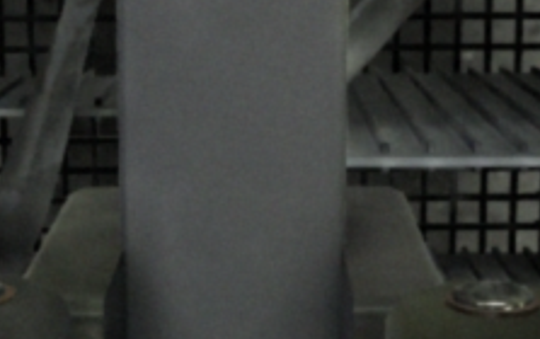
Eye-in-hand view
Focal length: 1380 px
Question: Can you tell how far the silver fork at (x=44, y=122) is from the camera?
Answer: In camera coordinates, the silver fork at (x=44, y=122) has a depth of 25.3 cm.

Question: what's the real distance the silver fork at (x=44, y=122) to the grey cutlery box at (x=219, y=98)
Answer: The real-world distance between the silver fork at (x=44, y=122) and the grey cutlery box at (x=219, y=98) is approximately 15.8 cm.

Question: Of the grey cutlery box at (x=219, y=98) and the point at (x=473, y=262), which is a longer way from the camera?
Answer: Of the grey cutlery box at (x=219, y=98) and the point at (x=473, y=262), the one sitting further away is the point at (x=473, y=262).

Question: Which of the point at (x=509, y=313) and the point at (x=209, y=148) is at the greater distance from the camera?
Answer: Given the point at (x=509, y=313) and the point at (x=209, y=148), the farther one from the lens is the point at (x=209, y=148).

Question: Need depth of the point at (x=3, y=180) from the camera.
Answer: The point at (x=3, y=180) sits 27.7 cm from the camera.

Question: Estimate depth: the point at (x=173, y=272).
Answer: From the lens, the point at (x=173, y=272) is about 10.0 cm away.

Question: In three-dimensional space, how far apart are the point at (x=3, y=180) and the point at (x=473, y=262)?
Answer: From the point at (x=3, y=180) to the point at (x=473, y=262) it is 10.5 cm.

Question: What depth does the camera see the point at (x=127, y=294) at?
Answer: From where the picture was taken, the point at (x=127, y=294) is about 10.1 cm away.

